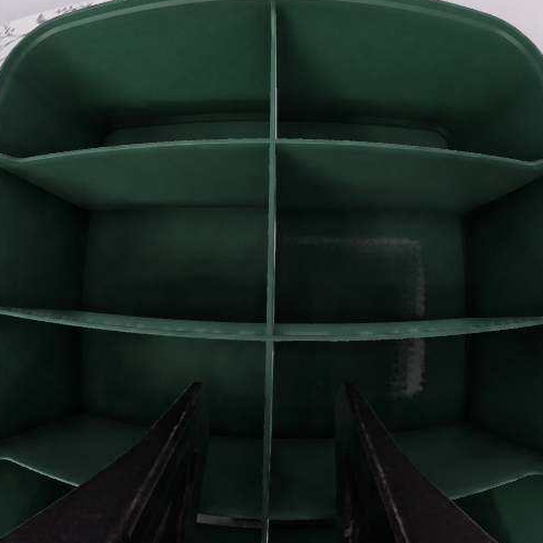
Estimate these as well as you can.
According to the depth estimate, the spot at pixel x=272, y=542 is 5 in from the camera.
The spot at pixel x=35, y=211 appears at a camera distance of 5 in.
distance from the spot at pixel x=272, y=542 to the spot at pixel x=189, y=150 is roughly 7 in
